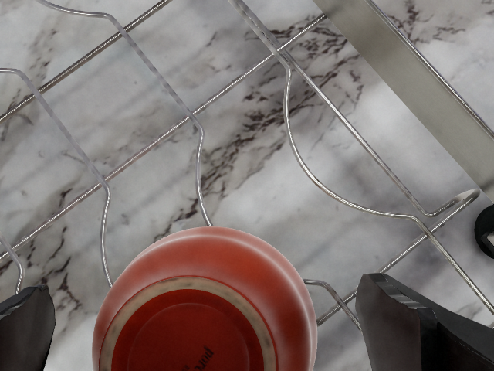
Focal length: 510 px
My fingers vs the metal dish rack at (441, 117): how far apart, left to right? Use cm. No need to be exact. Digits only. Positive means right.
8
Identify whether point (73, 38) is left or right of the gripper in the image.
left
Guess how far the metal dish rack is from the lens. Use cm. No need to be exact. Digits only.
16
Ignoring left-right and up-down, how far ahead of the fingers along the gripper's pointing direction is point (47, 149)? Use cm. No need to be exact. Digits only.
9
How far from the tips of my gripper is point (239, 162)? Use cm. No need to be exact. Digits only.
10
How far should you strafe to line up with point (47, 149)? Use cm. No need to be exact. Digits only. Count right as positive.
-7
